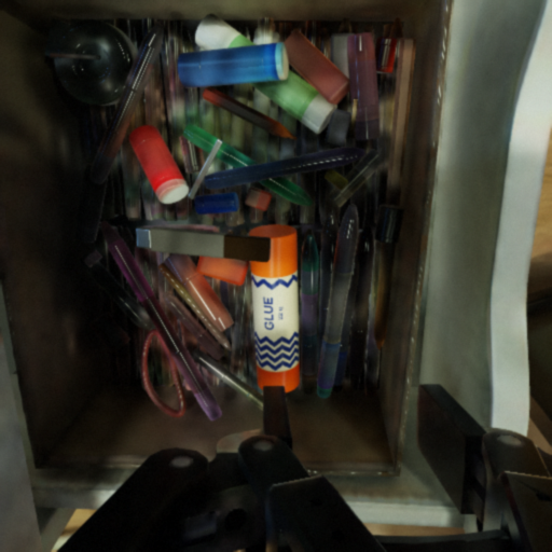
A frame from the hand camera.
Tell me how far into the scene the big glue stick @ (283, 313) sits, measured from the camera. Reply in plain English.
Roughly 27.4 cm from the viewpoint.

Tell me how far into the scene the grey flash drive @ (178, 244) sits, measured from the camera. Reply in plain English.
Roughly 26.2 cm from the viewpoint.

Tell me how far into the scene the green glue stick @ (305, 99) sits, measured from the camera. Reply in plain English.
Roughly 23.8 cm from the viewpoint.

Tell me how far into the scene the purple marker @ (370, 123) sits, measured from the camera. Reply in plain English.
Roughly 23.6 cm from the viewpoint.

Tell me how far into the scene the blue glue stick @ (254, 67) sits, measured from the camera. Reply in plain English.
Roughly 22.6 cm from the viewpoint.

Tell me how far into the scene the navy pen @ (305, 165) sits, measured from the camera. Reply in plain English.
Roughly 23.7 cm from the viewpoint.

